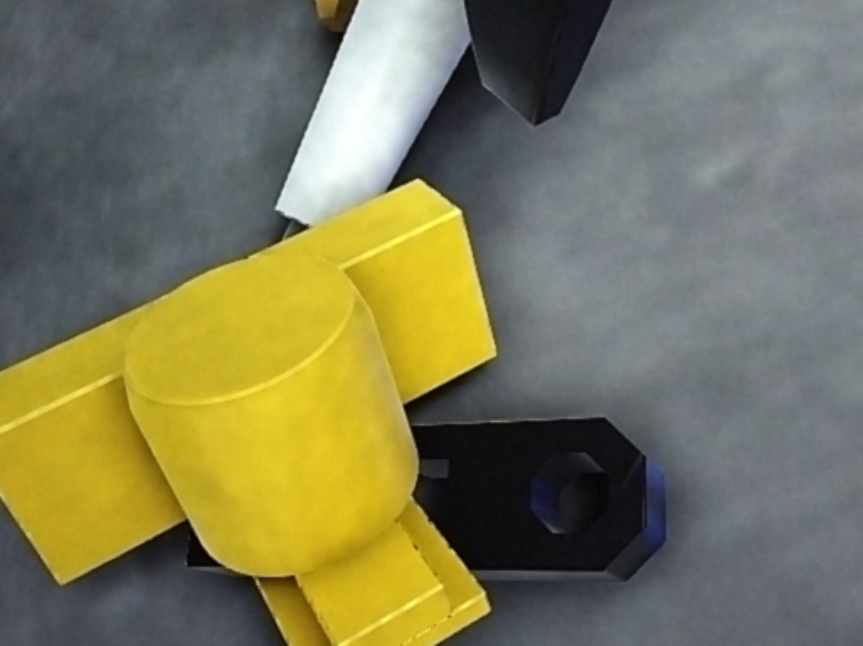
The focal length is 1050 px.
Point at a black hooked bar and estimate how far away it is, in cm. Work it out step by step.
Pixel: (520, 483)
Edges: (447, 499), (665, 499)
Size in pixels = 665 - 447 = 218 px
Physical size: about 2.2 cm
Depth = focal length * physical size / size in pixels = 1050 * 2.2 / 218 = 10.6 cm
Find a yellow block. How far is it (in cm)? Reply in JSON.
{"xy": [128, 456], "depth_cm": 10.3}
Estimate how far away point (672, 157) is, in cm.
12.5
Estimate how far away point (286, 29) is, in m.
0.155
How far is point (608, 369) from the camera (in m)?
0.119
